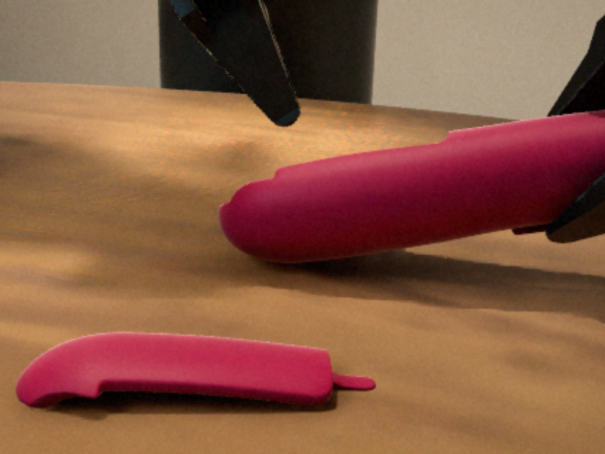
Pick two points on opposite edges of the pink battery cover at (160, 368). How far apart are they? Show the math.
True size ≈ 6.0 cm
Opposite edges: (24, 370), (331, 367)
Size in pixels = √((331 − 24)² + (370 − 367)²) = 307 px
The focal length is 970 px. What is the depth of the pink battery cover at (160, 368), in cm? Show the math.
Depth = focal length × true size / size in pixels = 970 × 6.0 / 307 = 19.0 cm
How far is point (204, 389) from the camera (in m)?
0.18
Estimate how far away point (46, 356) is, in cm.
19.1
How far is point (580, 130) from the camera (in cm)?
23.5
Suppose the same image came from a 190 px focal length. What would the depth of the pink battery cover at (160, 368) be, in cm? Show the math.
Depth = focal length × true size / size in pixels = 190 × 6.0 / 307 = 3.7 cm
